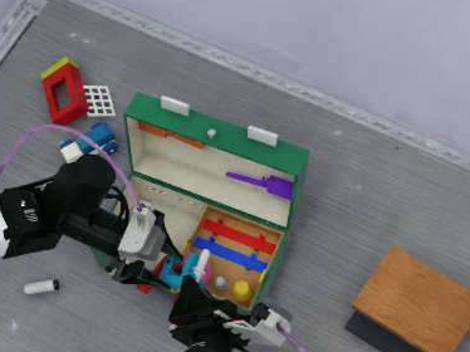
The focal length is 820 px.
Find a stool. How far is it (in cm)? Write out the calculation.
Location: (401, 302)
Opposite edges: (365, 282), (459, 342)
Apparent span = sqrt((459 - 365)^2 + (342 - 282)^2) = 112 px
Physical span: about 15.1 cm
Distance = focal length * physical span / apparent span = 820 * 15.1 / 112 = 110.6 cm
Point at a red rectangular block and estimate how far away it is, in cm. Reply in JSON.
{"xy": [68, 68], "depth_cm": 149.3}
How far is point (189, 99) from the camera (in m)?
1.499
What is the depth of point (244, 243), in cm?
131.1
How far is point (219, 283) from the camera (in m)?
1.269
